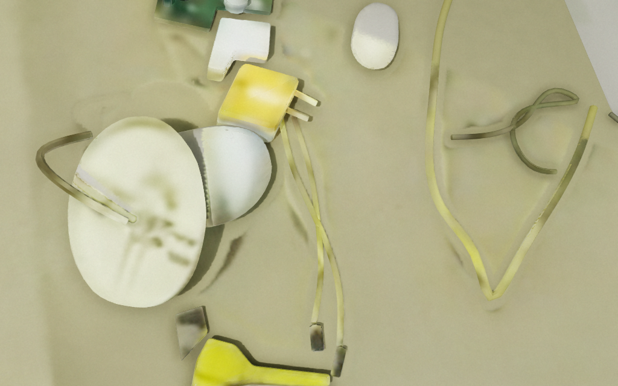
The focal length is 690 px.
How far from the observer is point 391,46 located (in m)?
0.623

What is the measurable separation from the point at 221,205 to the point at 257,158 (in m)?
0.052

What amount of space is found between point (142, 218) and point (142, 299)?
0.056 meters

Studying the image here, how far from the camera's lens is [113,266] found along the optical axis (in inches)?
18.61

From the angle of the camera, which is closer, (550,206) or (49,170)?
(49,170)

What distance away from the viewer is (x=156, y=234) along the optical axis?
47.9cm

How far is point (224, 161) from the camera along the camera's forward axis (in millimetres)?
524

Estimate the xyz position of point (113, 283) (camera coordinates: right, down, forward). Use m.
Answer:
(-0.135, 0.062, 0.473)

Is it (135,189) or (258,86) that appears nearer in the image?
(135,189)

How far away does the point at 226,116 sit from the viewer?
1.810ft

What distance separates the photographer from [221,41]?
1.919 ft

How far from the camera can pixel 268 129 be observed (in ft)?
1.825

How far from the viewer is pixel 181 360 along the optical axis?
495mm

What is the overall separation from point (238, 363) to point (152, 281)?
8.4 cm

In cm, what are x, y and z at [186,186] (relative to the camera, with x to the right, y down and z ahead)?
(-8.8, -0.5, 49.1)

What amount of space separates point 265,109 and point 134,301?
7.34 inches
